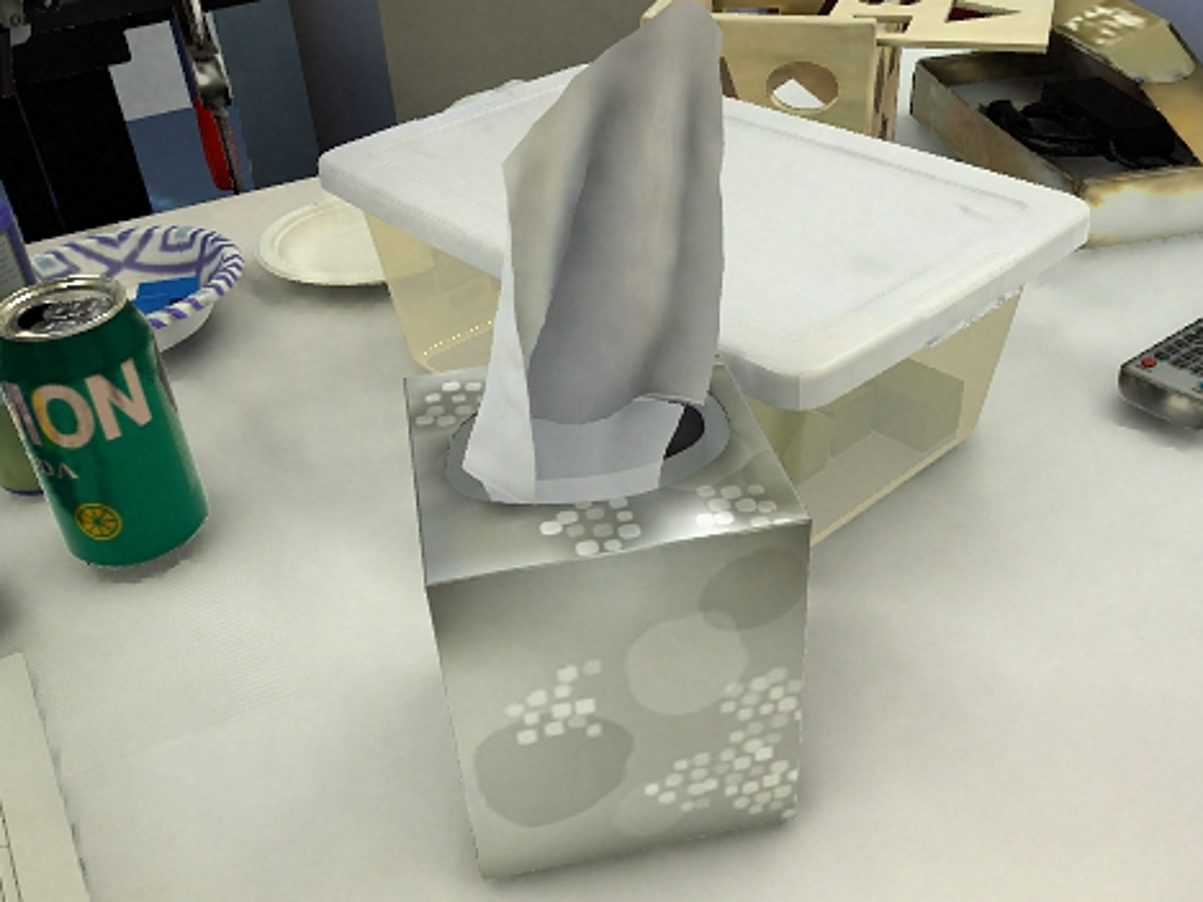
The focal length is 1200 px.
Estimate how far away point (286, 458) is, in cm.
61.2
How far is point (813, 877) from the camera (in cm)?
39.3
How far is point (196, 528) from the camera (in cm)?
55.0
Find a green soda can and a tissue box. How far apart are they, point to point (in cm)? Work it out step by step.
Green soda can: pixel (75, 389), depth ~ 48.2 cm
Tissue box: pixel (625, 494), depth ~ 35.1 cm
Difference in the image plane ~ 22.3 cm
Depth difference = 48.2 - 35.1 = 13.1 cm
Distance = sqrt(difference in the image plane**2 + depth difference**2) = sqrt(22.3**2 + 13.1**2) = 25.9 cm
